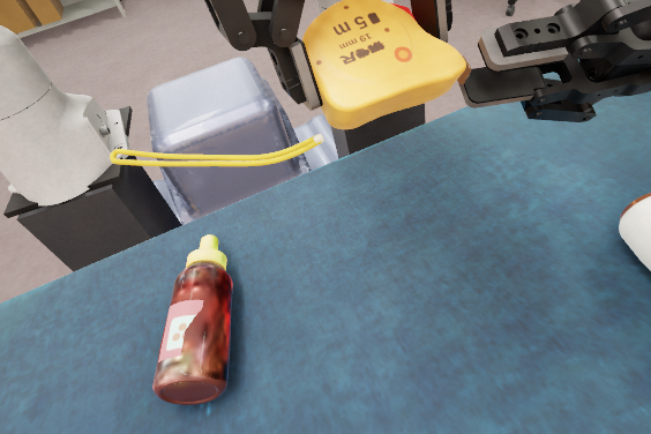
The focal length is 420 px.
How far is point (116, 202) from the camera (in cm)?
63.8
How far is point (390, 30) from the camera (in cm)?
21.7
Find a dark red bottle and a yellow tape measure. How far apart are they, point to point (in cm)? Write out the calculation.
Dark red bottle: at (201, 351), depth: about 34.7 cm
Yellow tape measure: at (386, 68), depth: about 20.8 cm
Difference across the image: about 24.4 cm
Depth difference = 34.7 - 20.8 = 13.9 cm
Total distance = sqrt(difference across the image^2 + depth difference^2) = sqrt(24.4^2 + 13.9^2) = 28.1 cm
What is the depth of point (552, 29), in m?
0.203
